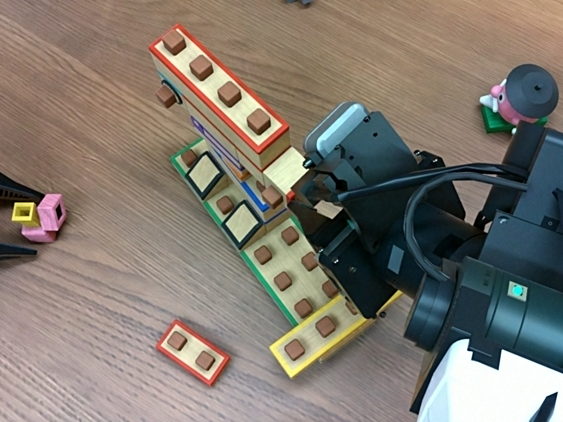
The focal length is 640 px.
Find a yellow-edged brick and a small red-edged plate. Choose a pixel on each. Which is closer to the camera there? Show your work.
Yellow-edged brick: at (324, 325), depth ≈ 53.2 cm
Small red-edged plate: at (187, 352), depth ≈ 58.9 cm
Compare the depths: 53.2 < 58.9
Closer to the camera: yellow-edged brick
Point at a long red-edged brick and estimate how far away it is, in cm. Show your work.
Location: (185, 67)
Edges: (160, 36), (280, 153)
Span in pixels = √((280 - 160)² + (153 - 36)²) = 168 px
Actual span ≈ 12.7 cm
Distance = focal length · actual span / span in pixels = 640 · 12.7 / 168 = 48.4 cm
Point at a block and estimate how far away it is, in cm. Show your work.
Location: (216, 179)
Edges: (194, 162), (218, 193)
Span in pixels = √((218 - 194)² + (193 - 162)²) = 39 px
Actual span ≈ 3.9 cm
Distance = focal length · actual span / span in pixels = 640 · 3.9 / 39 = 64.0 cm
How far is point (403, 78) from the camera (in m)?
0.698
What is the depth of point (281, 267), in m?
0.613
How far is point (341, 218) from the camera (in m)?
0.408
